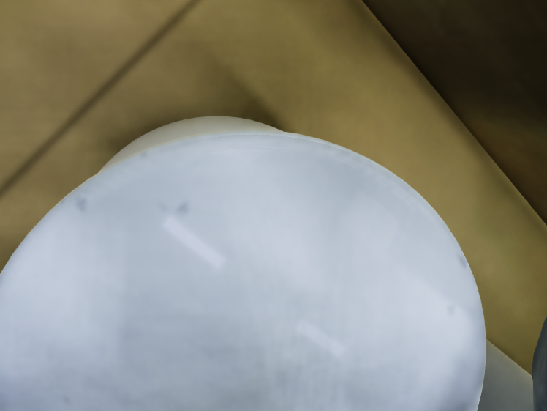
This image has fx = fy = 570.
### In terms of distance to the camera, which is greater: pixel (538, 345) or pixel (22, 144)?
Pixel (22, 144) lies farther out.

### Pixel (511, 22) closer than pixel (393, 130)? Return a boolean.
True

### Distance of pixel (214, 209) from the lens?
I'd say 8.9 cm.

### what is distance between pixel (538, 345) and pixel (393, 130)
Approximately 9.4 cm.

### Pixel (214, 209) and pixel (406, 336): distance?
Best guess: 4.1 cm.

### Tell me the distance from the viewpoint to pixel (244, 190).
9.0 cm from the camera.

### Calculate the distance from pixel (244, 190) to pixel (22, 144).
Roughly 9.9 cm.

